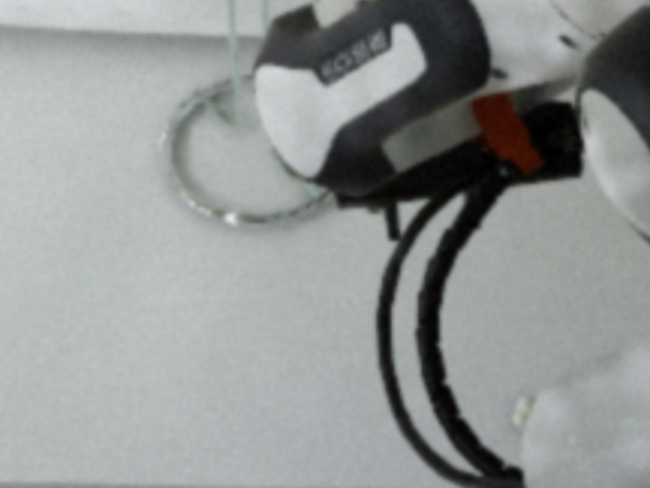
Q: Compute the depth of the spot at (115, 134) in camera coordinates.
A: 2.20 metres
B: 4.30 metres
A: A
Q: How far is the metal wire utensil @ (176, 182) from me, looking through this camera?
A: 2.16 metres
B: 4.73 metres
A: A
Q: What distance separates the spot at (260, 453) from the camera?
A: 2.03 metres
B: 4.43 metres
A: A
